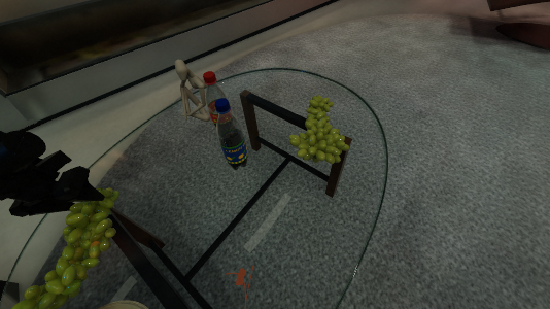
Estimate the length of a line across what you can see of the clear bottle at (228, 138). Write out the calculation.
True size ≈ 6.2 cm
Edges: (219, 142), (243, 134)
Apparent size = √((243 - 219)² + (142 - 134)²) = 25 px
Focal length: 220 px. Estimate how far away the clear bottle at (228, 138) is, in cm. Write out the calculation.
Distance = focal length × true size / apparent size = 220 × 6.2 / 25 = 54.6 cm
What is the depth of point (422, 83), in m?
1.441
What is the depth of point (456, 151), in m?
1.080
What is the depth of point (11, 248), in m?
0.887
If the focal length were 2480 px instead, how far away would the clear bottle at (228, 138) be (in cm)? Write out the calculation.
Distance = focal length × true size / apparent size = 2480 × 6.2 / 25 = 615.0 cm
